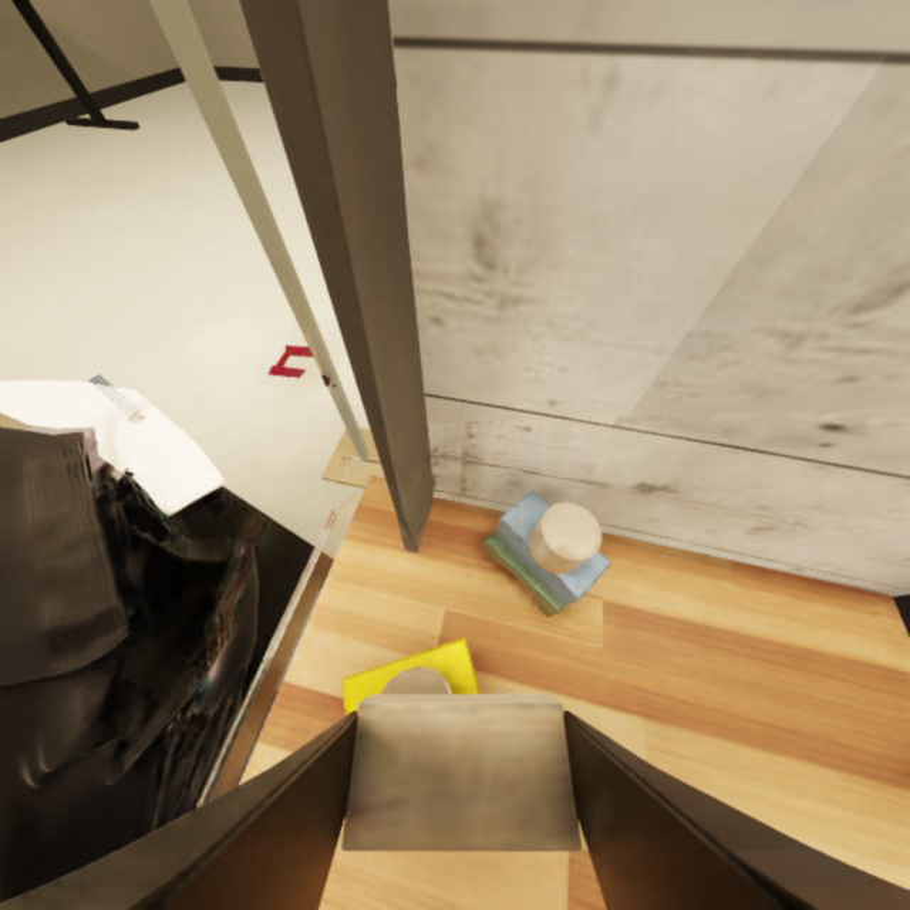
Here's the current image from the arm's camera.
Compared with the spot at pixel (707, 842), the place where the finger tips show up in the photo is higher.
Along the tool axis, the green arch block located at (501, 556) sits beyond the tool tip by 0.11 metres.
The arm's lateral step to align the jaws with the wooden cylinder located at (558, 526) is 0.05 metres right.
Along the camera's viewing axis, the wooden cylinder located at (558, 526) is 0.15 metres out.
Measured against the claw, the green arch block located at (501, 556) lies right.
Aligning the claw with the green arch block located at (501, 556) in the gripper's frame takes 0.03 metres right and 0.02 metres down.
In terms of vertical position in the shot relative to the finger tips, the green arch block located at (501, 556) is further up.
